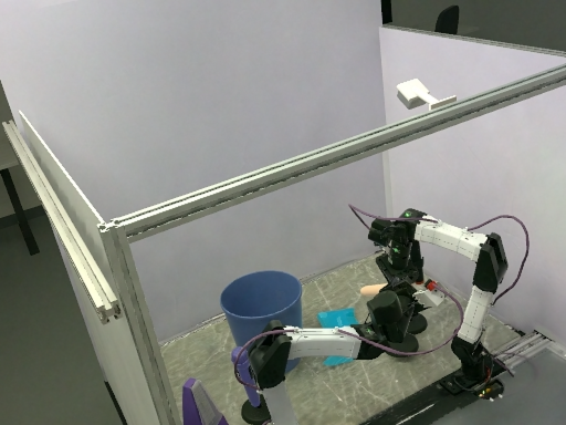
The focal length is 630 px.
I want to know how far the purple box at column 192, row 416 is from the camera. -> About 172 cm
Depth reading at the surface at column 522, row 186? -> About 187 cm
Quick one: depth of the surface at column 555, row 397? -> About 174 cm
